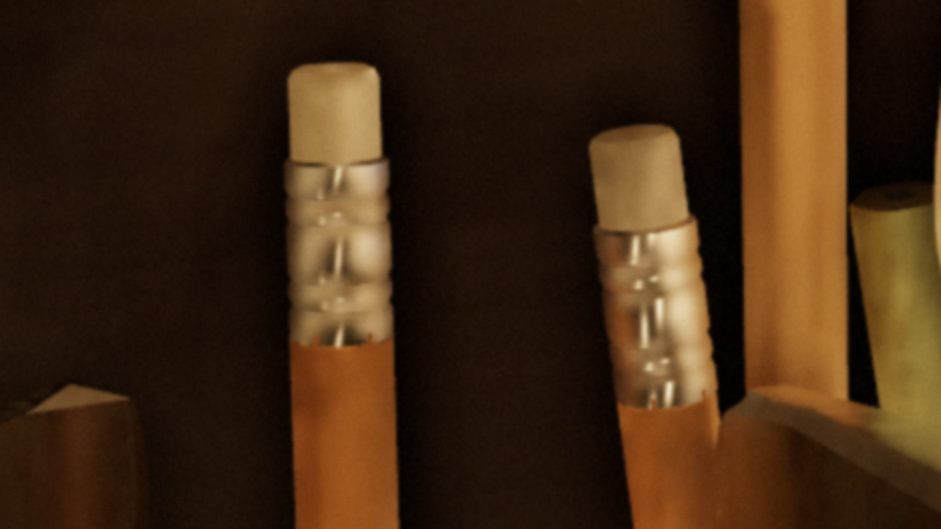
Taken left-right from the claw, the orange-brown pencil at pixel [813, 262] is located 1 inch to the right.
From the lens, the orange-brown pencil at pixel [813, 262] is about 4 inches away.
